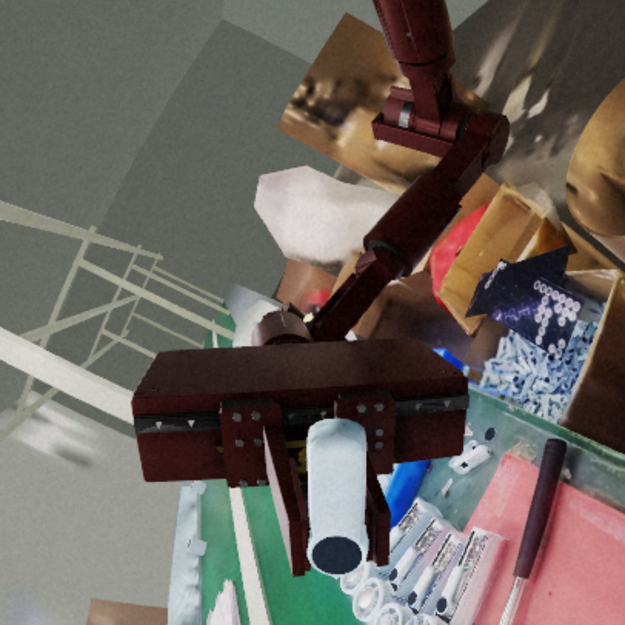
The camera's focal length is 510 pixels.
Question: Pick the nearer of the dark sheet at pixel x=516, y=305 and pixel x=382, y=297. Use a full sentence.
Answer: Of the dark sheet at pixel x=516, y=305 and pixel x=382, y=297, nearest the camera position is the dark sheet at pixel x=516, y=305.

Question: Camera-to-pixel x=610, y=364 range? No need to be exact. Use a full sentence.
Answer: In this image, the depth of pixel x=610, y=364 is roughly 27 in.

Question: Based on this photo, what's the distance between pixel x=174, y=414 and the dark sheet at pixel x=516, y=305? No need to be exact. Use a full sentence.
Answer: Taking depth into account, pixel x=174, y=414 and the dark sheet at pixel x=516, y=305 are 32 in apart.

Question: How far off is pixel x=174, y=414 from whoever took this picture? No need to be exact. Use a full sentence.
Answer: From the viewpoint of this photo, pixel x=174, y=414 is 9 in away.

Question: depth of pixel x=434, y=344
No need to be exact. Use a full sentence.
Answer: The range from the camera to pixel x=434, y=344 is 70 in.

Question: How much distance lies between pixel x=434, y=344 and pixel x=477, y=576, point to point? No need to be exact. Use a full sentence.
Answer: The 3D distance between pixel x=434, y=344 and pixel x=477, y=576 comes to 55 in.

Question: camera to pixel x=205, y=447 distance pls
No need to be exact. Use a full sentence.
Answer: The distance from the camera to pixel x=205, y=447 comes out to 9 in.

